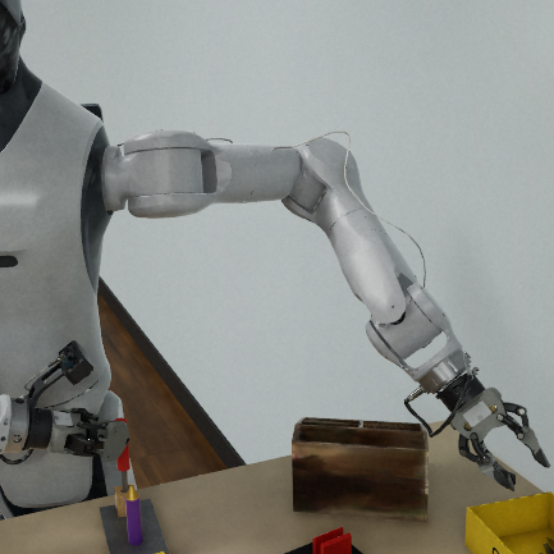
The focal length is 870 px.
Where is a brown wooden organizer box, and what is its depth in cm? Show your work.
Pixel: (385, 475)
Opposite edges: (291, 465), (428, 473)
Apparent size = sqrt((428 - 291)**2 + (473 - 465)**2) = 137 px
True size ~ 19.5 cm
Distance from the camera = focal length * true size / apparent size = 870 * 19.5 / 137 = 123.8 cm
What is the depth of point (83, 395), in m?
1.37
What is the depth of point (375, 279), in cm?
122.4
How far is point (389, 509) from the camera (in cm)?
127.3
